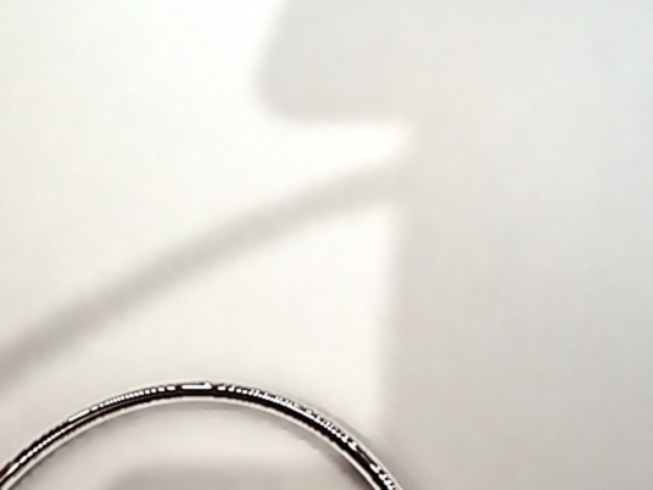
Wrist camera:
### How far is the thin metallic hoop at x=127, y=404 from pixel x=652, y=72?
A: 34 mm
B: 16 mm
C: 69 mm
D: 141 mm
C

### How far does pixel x=652, y=72 lie from the point of view of this shot?
A: 169 mm
B: 115 mm
B

### Estimate the real-world distance between pixel x=317, y=243 and pixel x=154, y=87.
A: 28 mm
B: 13 mm
C: 6 mm
A

### is the camera less than 70 mm away from pixel x=154, y=87
A: Yes
B: No
B

